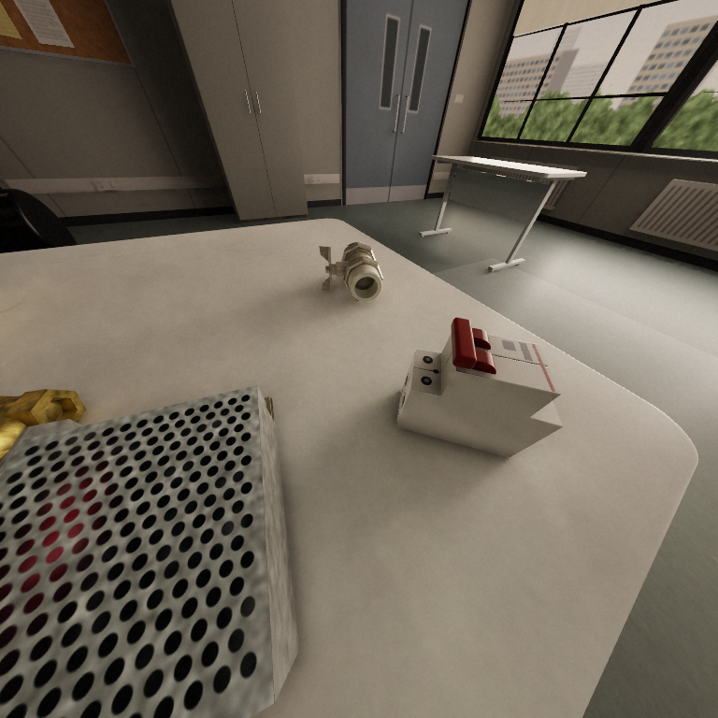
> Which is nearer in depth, the silver metal pipe fitting @ (366, 274) or the small white block @ (469, 386)? Answer in a sentence.
Of the silver metal pipe fitting @ (366, 274) and the small white block @ (469, 386), nearest the camera position is the small white block.
> I'd like the distance from the camera to pixel (688, 533). In cm, please. Answer in a sentence.
Along the camera's viewing axis, pixel (688, 533) is 72.5 cm out.
> Give the depth of pixel (283, 613) relative to the camera. In cm, please. Answer in a sentence.
Pixel (283, 613) sits 7.6 cm from the camera.
